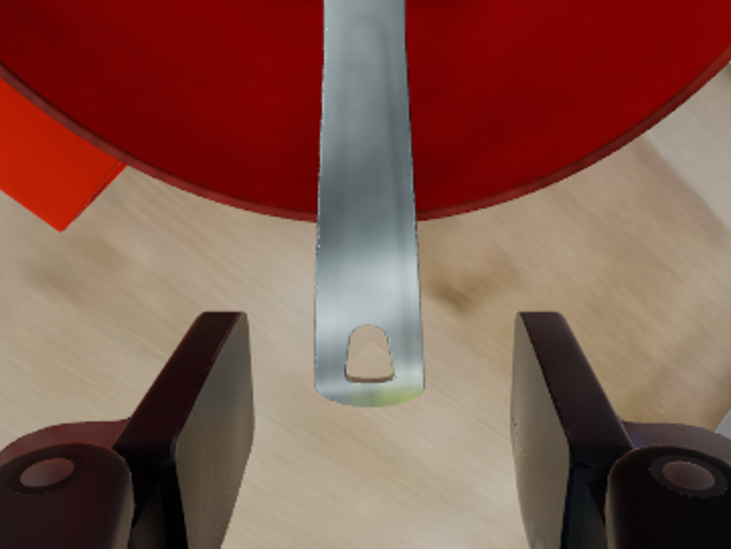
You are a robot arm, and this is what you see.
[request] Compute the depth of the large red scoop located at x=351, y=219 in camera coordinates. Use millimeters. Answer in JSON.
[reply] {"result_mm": 108}
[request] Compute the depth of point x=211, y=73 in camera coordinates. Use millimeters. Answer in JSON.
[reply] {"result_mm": 137}
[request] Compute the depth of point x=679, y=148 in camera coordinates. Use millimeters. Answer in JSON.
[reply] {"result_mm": 186}
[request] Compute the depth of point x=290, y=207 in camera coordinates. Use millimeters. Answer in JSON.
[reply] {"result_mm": 110}
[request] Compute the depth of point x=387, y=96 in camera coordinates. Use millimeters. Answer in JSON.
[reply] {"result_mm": 102}
